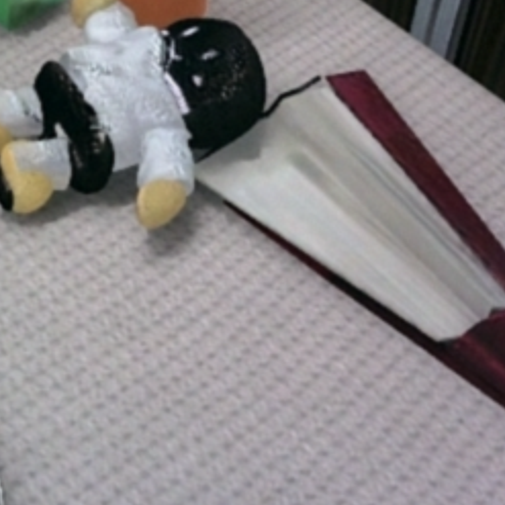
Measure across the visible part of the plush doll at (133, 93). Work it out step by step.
Actual size: about 15.4 cm
Edge pixels: (29, 212), (200, 18)
Size in the image = sqrt((200 - 29)^2 + (212 - 18)^2) = 259 px
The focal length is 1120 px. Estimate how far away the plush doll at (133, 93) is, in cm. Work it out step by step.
Distance = focal length * actual size / size in the image = 1120 * 15.4 / 259 = 66.6 cm
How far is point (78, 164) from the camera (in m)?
0.643
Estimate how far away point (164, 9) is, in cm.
71.5
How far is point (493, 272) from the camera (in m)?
0.622
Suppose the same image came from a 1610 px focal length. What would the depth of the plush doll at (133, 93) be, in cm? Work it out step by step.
Distance = focal length * actual size / size in the image = 1610 * 15.4 / 259 = 95.7 cm
